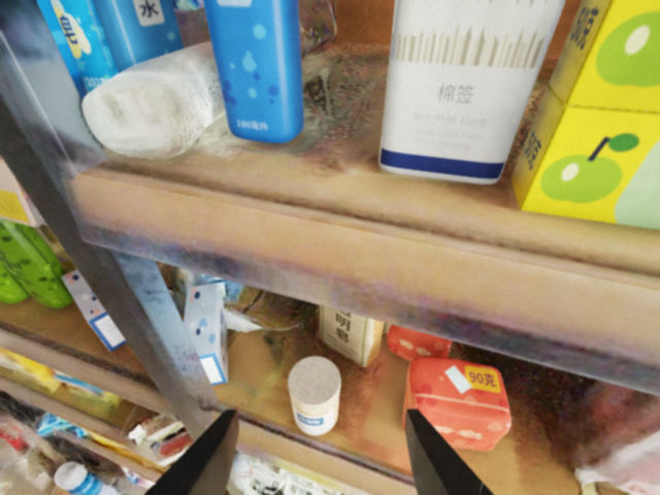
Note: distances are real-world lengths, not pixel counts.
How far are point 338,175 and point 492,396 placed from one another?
0.256 m

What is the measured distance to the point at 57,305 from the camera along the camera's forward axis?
443mm

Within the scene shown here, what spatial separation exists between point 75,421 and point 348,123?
2.448ft

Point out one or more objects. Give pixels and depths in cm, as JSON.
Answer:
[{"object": "blue bottle", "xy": [274, 111], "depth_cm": 17.3}, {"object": "beige toothpick tub", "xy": [315, 425], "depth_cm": 31.0}]

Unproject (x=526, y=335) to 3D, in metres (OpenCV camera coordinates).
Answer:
(0.072, 0.032, 0.120)

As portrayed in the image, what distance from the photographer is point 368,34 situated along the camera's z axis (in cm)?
43.8

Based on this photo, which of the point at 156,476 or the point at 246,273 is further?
the point at 156,476

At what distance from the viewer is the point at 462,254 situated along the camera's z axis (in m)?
0.116

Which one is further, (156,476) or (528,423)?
(156,476)

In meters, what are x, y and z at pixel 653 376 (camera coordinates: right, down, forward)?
(0.110, 0.044, 0.112)

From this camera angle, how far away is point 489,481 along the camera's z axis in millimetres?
299

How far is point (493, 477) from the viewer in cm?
30.0

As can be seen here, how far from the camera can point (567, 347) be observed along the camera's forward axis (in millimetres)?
117

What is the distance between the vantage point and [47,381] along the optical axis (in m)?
0.623

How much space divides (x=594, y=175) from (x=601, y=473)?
0.295 meters

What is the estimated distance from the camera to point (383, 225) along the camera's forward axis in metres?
0.129

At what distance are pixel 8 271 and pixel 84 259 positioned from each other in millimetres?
343

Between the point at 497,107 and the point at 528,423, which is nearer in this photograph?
the point at 497,107
